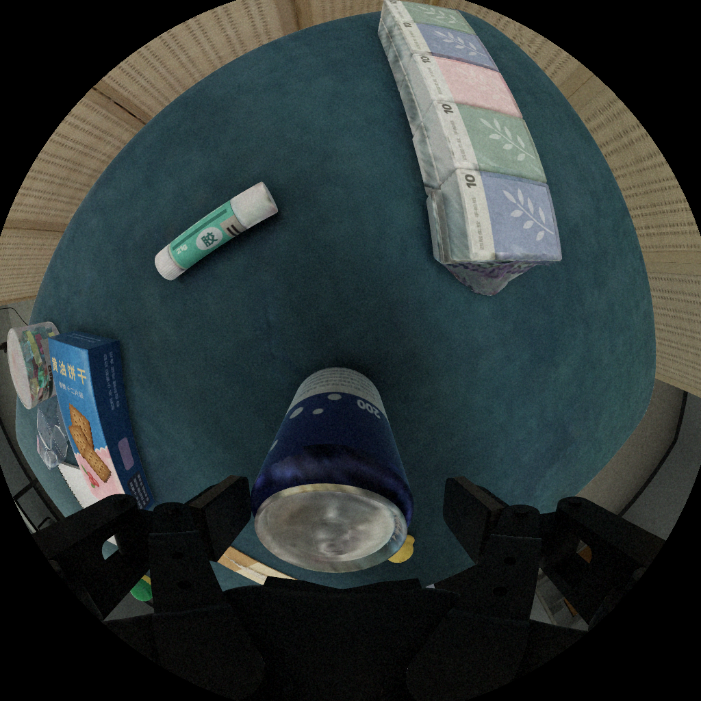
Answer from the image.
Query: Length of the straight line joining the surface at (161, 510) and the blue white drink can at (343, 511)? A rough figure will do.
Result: About 6 centimeters
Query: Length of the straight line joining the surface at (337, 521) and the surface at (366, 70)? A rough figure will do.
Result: About 31 centimeters
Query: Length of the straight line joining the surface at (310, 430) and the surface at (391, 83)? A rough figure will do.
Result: About 27 centimeters
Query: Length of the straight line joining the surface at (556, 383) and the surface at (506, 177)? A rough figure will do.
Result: About 19 centimeters
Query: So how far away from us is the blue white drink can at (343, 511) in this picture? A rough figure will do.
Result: About 7 centimeters
